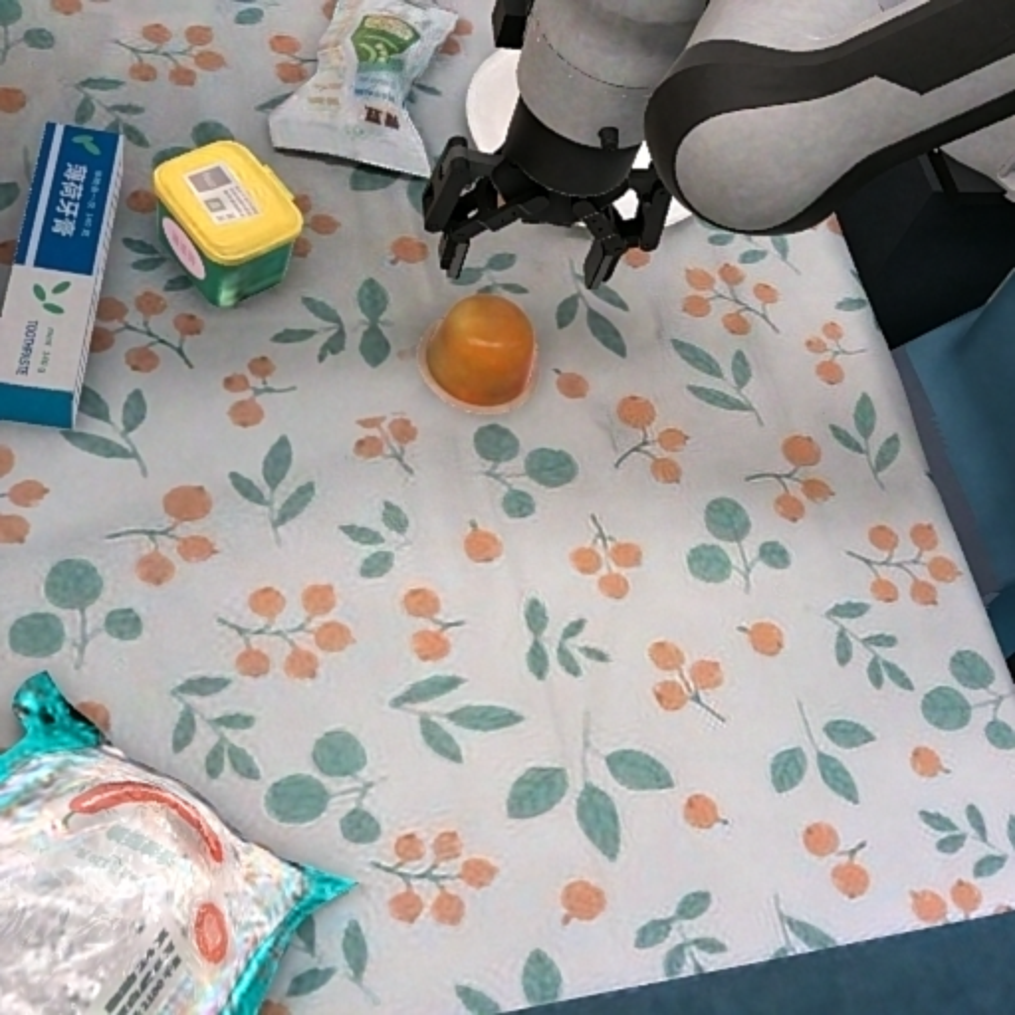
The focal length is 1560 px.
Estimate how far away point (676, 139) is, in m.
0.71
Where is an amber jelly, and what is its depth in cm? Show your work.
Position in the image: (498, 343)
Opposite edges: (442, 399), (526, 315)
Span in pixels = sqrt((526 - 442)**2 + (399 - 315)**2) = 119 px
Physical span ~ 8.0 cm
Distance = focal length * physical span / span in pixels = 1560 * 8.0 / 119 = 104.9 cm
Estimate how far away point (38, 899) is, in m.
0.79
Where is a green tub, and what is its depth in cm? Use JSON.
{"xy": [228, 284], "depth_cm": 102.8}
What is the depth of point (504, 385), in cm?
104.9
